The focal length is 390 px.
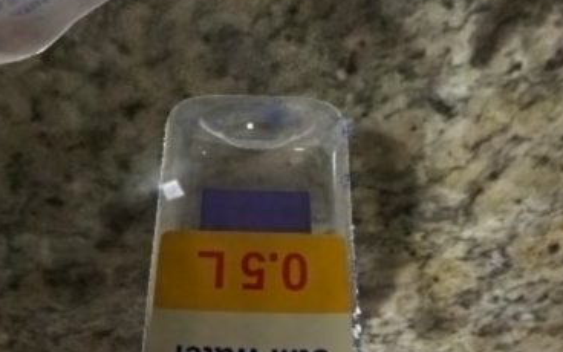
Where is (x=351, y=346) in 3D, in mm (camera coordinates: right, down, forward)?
(17, 42, 106)

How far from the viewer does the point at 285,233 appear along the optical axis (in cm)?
10.6

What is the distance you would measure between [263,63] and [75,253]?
0.458ft

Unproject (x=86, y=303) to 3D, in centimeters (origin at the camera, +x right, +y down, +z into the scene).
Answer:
(-11.0, 6.9, 22.1)

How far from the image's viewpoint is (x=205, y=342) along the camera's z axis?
10.0 cm

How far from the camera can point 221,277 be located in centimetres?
10.3

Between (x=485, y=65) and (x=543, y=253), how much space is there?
0.110m

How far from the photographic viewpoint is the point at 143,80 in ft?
0.507

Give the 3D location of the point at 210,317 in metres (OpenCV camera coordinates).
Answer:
(-0.019, 0.034, 0.101)

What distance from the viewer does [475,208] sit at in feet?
0.636

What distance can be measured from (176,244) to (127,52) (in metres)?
0.086

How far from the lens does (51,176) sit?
0.177 metres

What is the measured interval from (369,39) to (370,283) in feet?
0.426

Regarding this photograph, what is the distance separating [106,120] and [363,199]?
0.400ft

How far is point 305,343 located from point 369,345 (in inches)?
6.28

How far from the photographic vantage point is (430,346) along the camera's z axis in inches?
9.66

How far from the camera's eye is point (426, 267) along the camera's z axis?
21.2 centimetres

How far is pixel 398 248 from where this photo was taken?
8.09 inches
